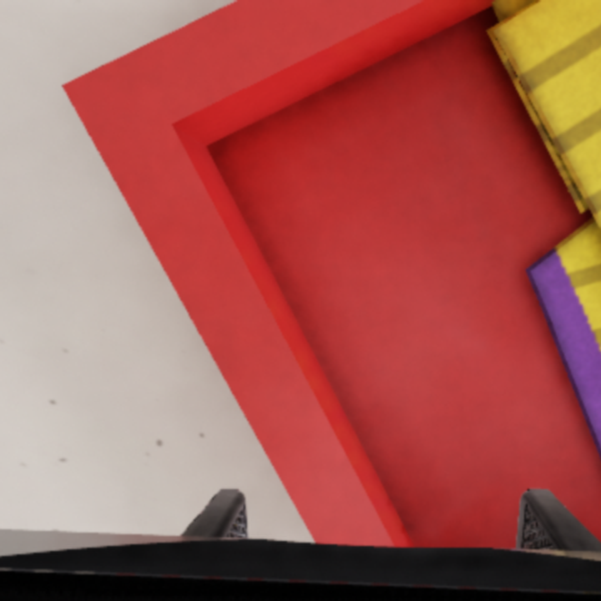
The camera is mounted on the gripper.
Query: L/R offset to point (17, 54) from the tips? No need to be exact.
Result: With respect to the gripper tips, the lateral displacement of point (17, 54) is 13 cm left.
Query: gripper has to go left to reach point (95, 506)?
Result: Yes
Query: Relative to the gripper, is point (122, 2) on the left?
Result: Yes
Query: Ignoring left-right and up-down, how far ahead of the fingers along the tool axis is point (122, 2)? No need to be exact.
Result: The forward offset of point (122, 2) from the gripper's fingertips along the tool axis is 14 cm.
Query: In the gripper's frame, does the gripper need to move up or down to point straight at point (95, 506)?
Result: For pointing at point (95, 506), the required vertical shift in the gripper frame is down.
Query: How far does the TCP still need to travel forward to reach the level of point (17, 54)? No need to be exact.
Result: Along the tool axis, point (17, 54) sits beyond the tool tip by 13 cm.
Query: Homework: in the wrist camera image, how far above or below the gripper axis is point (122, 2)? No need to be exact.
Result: In the wrist view, the vertical jog that puts the tool tip in line with point (122, 2) is 12 cm up.
